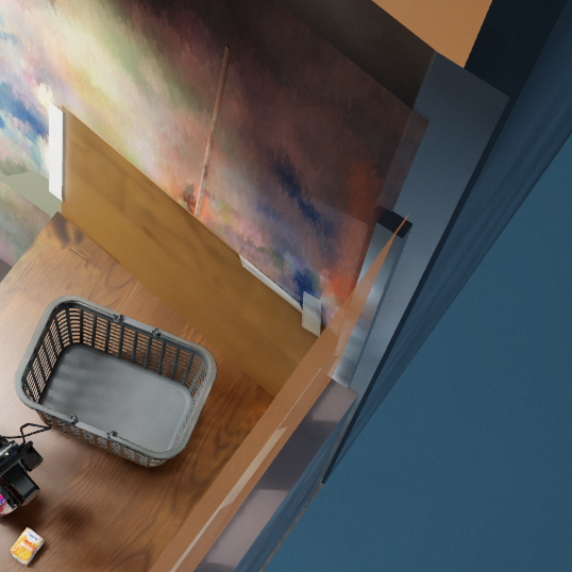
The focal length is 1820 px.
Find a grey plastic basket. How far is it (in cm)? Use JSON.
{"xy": [81, 388], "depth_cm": 457.3}
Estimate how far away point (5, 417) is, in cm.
457.7
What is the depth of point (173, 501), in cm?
451.0
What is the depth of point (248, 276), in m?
4.128
